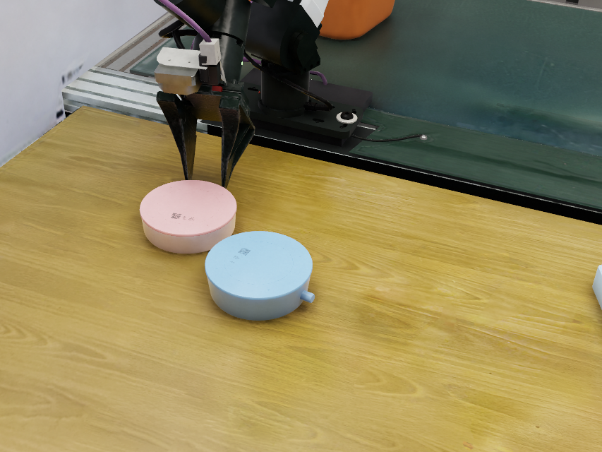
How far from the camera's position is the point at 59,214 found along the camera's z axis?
933mm

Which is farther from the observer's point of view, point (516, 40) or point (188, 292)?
point (516, 40)

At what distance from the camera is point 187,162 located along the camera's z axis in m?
0.940

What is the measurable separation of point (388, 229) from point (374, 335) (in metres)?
0.172

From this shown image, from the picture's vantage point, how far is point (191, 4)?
854mm

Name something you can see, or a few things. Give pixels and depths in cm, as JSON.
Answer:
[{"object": "blue round socket", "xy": [248, 288], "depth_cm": 78.7}, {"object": "pink round socket", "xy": [202, 205], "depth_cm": 90.3}]

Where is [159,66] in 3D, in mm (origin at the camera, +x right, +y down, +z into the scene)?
(-141, -158, 831)

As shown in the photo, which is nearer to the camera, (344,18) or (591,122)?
(591,122)

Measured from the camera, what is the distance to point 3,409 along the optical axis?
70.4 centimetres

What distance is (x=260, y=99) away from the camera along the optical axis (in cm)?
109.4

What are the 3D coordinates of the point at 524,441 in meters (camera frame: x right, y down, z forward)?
(0.184, 0.178, 0.692)

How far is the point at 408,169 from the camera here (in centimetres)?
103.2

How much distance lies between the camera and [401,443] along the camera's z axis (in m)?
0.687

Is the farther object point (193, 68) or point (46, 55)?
point (46, 55)

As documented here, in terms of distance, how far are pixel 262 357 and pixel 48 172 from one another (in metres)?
0.402

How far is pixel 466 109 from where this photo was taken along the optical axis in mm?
1156

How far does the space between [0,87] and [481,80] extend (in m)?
0.667

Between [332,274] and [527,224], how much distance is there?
243mm
